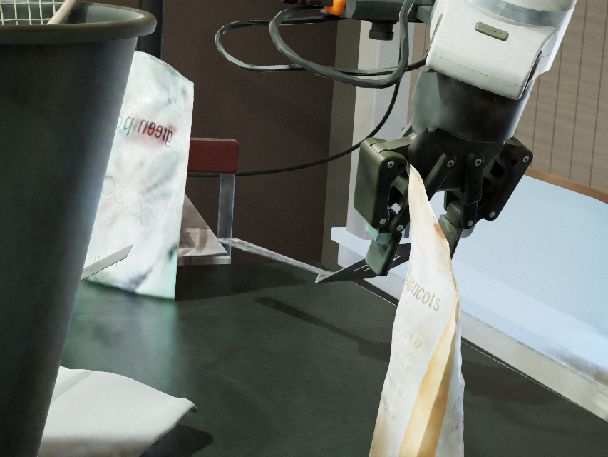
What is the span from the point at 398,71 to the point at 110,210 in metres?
0.471

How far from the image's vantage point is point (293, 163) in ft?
9.366

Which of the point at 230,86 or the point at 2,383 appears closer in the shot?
the point at 2,383

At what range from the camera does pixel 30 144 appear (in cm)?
67.3

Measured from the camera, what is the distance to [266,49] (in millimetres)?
2791

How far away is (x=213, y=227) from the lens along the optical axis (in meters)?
2.819

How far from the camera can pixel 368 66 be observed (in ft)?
8.810

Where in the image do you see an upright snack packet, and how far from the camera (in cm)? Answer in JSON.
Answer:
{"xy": [423, 381], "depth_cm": 79.1}

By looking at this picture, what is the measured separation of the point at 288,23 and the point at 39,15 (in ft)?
0.937

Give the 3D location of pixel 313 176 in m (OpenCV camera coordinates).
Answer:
(0.017, -0.093, 2.876)

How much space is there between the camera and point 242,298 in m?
1.384

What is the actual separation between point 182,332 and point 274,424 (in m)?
0.231

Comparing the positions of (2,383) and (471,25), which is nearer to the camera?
(2,383)

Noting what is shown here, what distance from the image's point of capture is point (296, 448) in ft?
3.299

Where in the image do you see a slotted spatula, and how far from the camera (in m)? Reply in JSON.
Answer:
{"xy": [358, 272], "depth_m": 1.200}

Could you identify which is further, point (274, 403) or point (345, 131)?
point (345, 131)

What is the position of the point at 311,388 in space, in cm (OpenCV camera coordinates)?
(0.6, 11.3, 113.5)

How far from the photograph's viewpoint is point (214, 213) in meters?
2.814

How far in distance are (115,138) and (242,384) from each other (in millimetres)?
356
